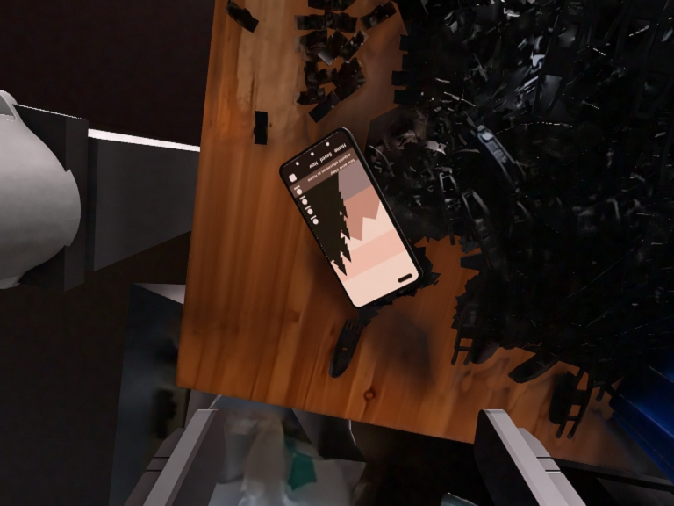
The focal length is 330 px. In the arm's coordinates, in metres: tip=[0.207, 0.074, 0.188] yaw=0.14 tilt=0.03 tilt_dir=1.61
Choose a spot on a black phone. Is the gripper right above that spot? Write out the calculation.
Black phone: at (343, 172)
Where the gripper would land: (340, 257)
Offset right in the image ≈ 0.003 m
Offset up in the image ≈ 0.082 m
Image right, in the arm's axes = (cos(yaw), sin(yaw)) = (cos(0.14), sin(0.14)) = (0.990, 0.140)
Image up, in the arm's axes = (-sin(yaw), cos(yaw)) = (-0.140, 0.990)
Move = offset right * image right + offset up * image up = 0.003 * (0.990, 0.140) + 0.082 * (-0.140, 0.990) = (-0.009, 0.082) m
Target = tip + move = (0.207, 0.074) + (-0.009, 0.082) = (0.198, 0.156) m
Distance to move = sqrt((-0.009)^2 + 0.082^2) = 0.082 m
Lined up (within 0.02 m)? 0.082 >= 0.02, so no
